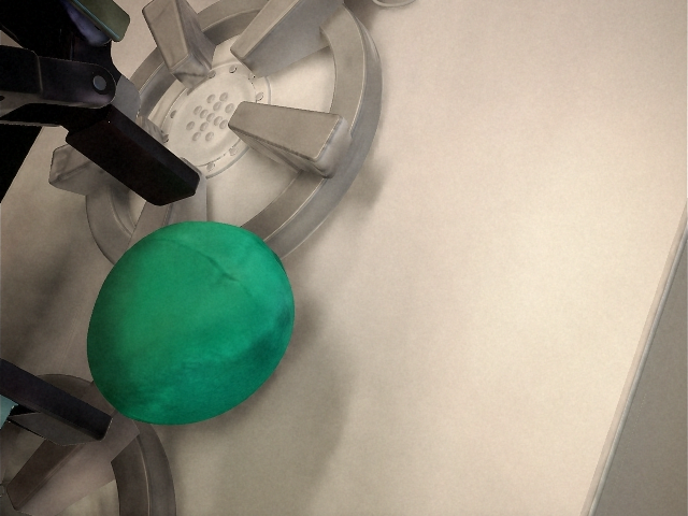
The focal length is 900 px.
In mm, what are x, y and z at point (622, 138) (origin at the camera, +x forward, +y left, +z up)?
(257, -80, 34)

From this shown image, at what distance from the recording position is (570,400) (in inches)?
9.12

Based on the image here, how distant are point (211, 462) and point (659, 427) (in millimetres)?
138

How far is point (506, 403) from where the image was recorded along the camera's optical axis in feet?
0.788

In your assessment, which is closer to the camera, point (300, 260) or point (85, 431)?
point (85, 431)

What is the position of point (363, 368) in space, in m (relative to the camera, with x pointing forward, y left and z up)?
(0.269, -0.006, -0.033)

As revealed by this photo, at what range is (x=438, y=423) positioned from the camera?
248mm

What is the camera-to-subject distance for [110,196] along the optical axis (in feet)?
1.153

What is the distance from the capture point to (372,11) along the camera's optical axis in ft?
1.103

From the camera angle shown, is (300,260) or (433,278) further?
(300,260)

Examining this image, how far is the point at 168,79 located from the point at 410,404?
0.192m

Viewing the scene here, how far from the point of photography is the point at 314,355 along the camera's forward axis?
28.0cm

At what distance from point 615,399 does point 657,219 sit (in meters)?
0.051

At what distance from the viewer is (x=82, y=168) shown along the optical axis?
346 millimetres

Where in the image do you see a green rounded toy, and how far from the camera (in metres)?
[169,329], 0.236 metres

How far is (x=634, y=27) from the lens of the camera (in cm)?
27.2

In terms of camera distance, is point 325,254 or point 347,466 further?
point 325,254

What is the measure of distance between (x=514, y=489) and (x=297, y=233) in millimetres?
114
